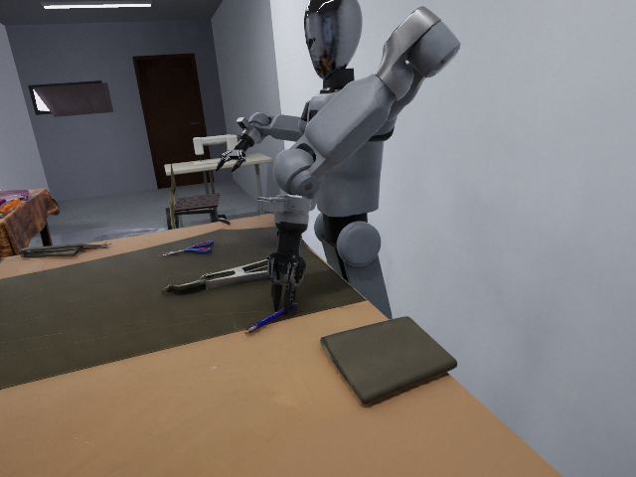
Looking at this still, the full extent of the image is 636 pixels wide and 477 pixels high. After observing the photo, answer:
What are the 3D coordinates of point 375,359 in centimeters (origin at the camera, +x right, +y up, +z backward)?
(9.7, -20.5, -76.1)

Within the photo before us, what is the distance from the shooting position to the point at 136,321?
1.004 meters

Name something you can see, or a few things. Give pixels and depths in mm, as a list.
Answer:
- metal spring clamp (237, 274): 1161 mm
- dark square slab (359, 353): 781 mm

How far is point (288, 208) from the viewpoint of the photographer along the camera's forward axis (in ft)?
3.014

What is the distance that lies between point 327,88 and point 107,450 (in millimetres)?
1078

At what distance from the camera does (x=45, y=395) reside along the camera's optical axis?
772mm

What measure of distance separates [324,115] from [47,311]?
0.818 m

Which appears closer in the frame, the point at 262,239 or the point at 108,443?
the point at 108,443

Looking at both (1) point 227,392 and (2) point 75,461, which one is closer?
(2) point 75,461

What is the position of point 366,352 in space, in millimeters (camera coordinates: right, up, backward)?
(84, -199, -783)

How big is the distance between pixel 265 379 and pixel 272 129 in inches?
54.53

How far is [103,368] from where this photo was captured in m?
0.837

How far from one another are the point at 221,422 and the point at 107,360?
322 mm

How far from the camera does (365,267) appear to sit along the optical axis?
4.784ft

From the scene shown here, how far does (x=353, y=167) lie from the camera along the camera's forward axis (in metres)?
1.335

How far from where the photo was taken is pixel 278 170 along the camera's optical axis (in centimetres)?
91.6

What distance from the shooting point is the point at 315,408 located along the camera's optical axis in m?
0.684

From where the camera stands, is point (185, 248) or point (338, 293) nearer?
point (338, 293)
